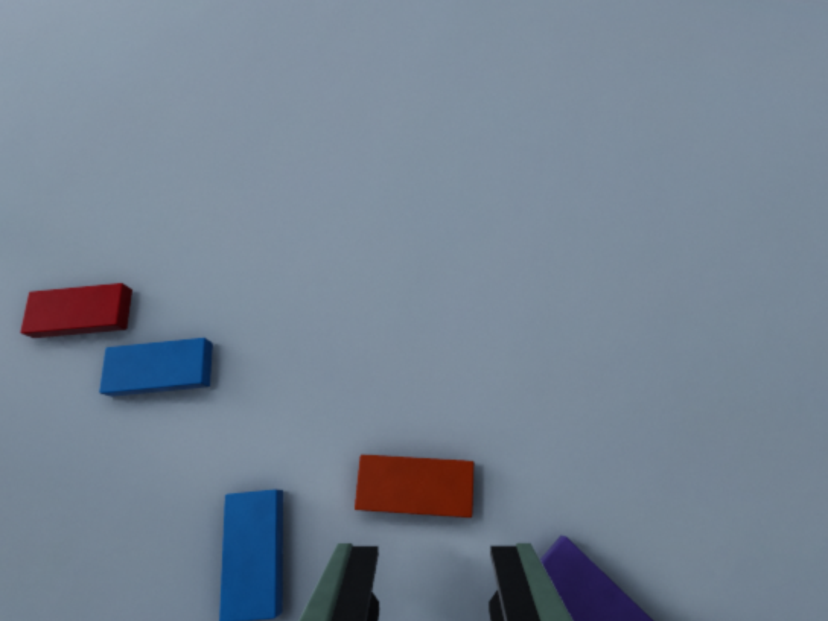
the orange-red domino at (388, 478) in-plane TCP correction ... Left by 17 mm, up by 12 mm.
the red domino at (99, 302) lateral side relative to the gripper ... Left.
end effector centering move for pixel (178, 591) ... Left by 96 mm, down by 30 mm.
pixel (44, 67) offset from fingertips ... Left by 220 mm, up by 204 mm, forward by 163 mm.
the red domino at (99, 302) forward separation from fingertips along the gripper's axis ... 84 mm.
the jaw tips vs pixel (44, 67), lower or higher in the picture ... Lower.
